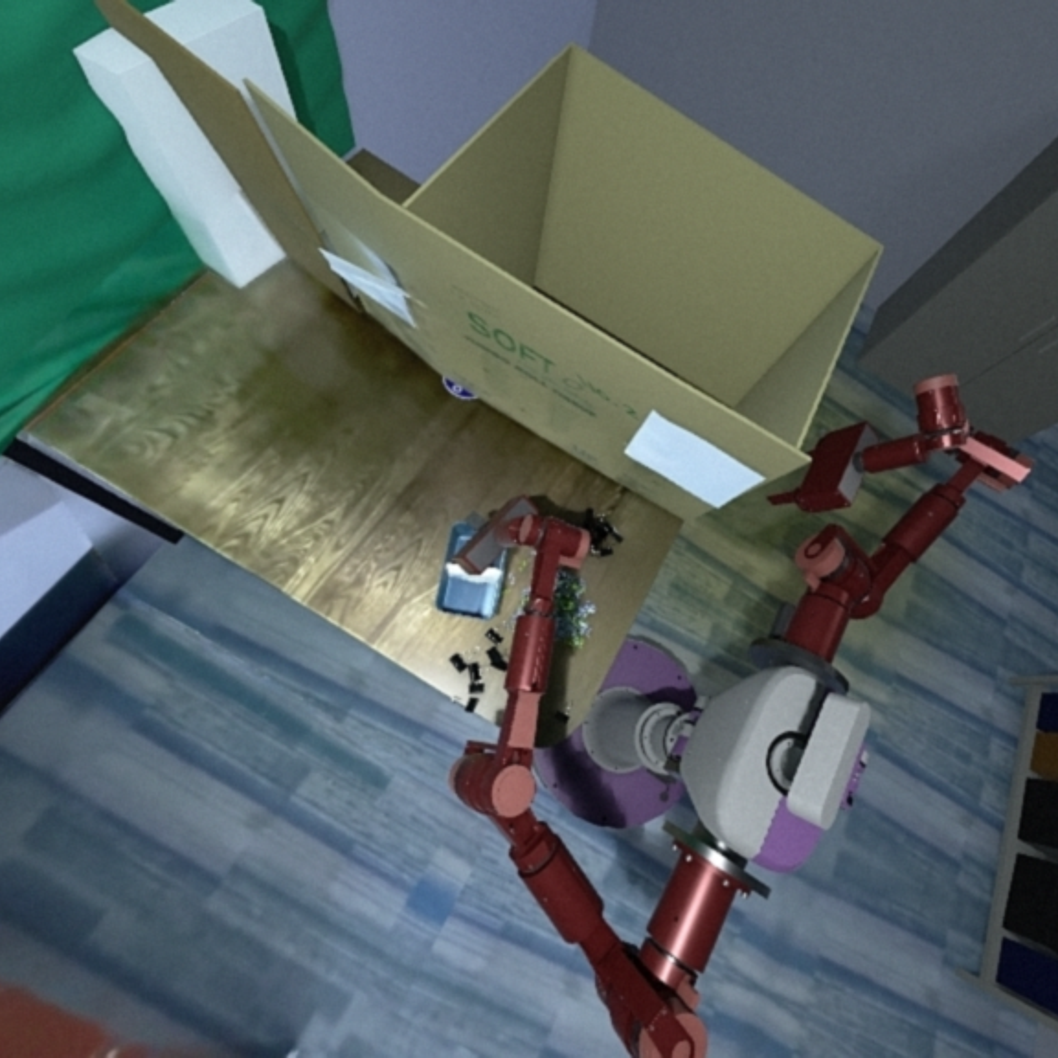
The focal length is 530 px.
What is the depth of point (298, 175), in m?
0.940
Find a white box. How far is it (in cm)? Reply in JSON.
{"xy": [212, 215], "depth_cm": 115.4}
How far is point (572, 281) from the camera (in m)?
1.474
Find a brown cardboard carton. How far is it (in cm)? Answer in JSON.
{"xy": [504, 208], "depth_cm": 109.2}
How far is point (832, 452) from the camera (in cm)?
92.6
